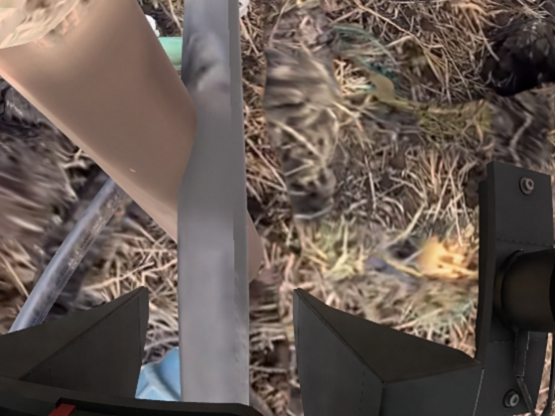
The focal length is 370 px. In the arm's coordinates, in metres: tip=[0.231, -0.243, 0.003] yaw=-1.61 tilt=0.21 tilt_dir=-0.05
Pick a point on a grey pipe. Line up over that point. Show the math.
Grey pipe: at (215, 56)
Spot straight below the gripper: (221, 324)
Error right in the picture ≈ -0.002 m
Error up in the picture ≈ 0.104 m
Picture right, in the arm's axes = (cos(yaw), sin(yaw)) = (cos(-1.61), sin(-1.61)) = (-0.039, -0.999)
Picture up, in the arm's axes = (-sin(yaw), cos(yaw)) = (0.999, -0.039)
Move = error right × picture right + error up × picture up = -0.002 × (-0.039, -0.999) + 0.104 × (0.999, -0.039) = (0.104, -0.002) m
New position = tip + move = (0.231, -0.243) + (0.104, -0.002) = (0.335, -0.245) m
Distance to move = √(0.104² + (-0.002)²) = 0.104 m
Lined up already (within 0.02 m)? 0.104 ≥ 0.02, so no
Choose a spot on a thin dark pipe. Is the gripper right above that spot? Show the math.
Thin dark pipe: at (73, 246)
Spot straight below the gripper: (221, 324)
Error right in the picture ≈ -0.101 m
Error up in the picture ≈ 0.035 m
Picture right, in the arm's axes = (cos(yaw), sin(yaw)) = (cos(-1.61), sin(-1.61)) = (-0.039, -0.999)
Picture up, in the arm's axes = (-sin(yaw), cos(yaw)) = (0.999, -0.039)
Move = error right × picture right + error up × picture up = -0.101 × (-0.039, -0.999) + 0.035 × (0.999, -0.039) = (0.039, 0.100) m
New position = tip + move = (0.231, -0.243) + (0.039, 0.100) = (0.270, -0.143) m
Distance to move = √(0.039² + 0.100²) = 0.107 m
Lined up (within 0.02 m)? 0.107 ≥ 0.02, so no
